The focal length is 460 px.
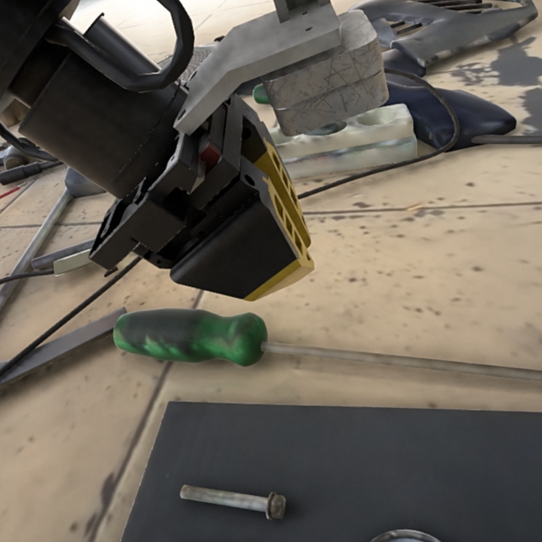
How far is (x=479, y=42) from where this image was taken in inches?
23.68

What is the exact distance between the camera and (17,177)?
1.910ft

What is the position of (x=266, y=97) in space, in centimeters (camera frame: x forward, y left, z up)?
(59.5, 0.6, 22.3)

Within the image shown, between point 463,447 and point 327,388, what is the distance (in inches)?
3.09

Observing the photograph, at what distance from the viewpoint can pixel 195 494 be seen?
227 mm

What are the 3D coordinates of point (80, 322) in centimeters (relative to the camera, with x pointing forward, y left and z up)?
(36.2, 14.8, -4.0)

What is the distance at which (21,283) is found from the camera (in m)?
0.418

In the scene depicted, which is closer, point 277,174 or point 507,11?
point 277,174

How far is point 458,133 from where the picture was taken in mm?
425

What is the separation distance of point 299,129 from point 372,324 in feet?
0.548

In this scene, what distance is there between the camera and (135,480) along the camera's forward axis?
253mm

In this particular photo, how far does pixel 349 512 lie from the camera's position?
0.697 feet

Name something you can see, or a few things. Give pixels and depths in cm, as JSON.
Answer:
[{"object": "grey bolt", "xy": [244, 500], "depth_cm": 21.8}, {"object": "black cord", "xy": [336, 184], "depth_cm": 42.0}, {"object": "flat file", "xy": [34, 363], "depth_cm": 31.7}, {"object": "louvred cover", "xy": [454, 33], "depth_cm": 61.1}, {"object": "green handled screwdriver", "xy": [175, 338], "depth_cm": 28.9}]

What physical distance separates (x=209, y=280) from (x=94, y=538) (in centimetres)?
14.6

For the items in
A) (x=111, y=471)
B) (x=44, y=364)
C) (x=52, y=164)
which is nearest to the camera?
(x=111, y=471)

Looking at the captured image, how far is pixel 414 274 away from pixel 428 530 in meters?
0.172

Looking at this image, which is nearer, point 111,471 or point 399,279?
point 111,471

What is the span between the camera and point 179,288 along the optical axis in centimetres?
36.8
